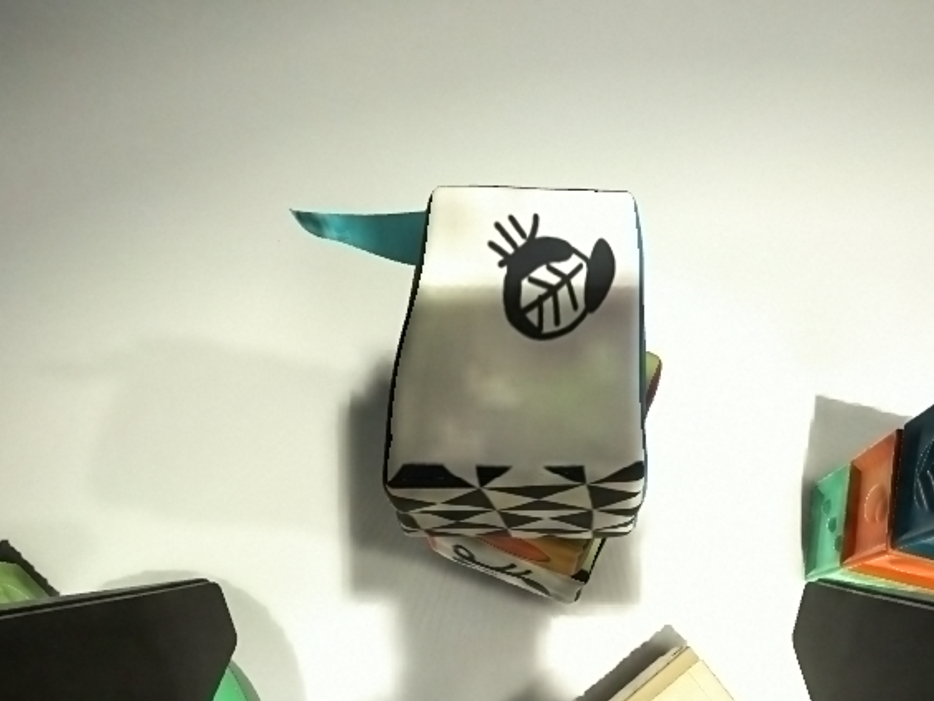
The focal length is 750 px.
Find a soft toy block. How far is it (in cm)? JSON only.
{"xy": [539, 294], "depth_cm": 18.9}
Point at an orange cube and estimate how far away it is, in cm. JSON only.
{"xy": [880, 488], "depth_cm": 32.6}
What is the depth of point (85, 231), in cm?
46.8
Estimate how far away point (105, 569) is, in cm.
40.0
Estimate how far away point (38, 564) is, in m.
0.401
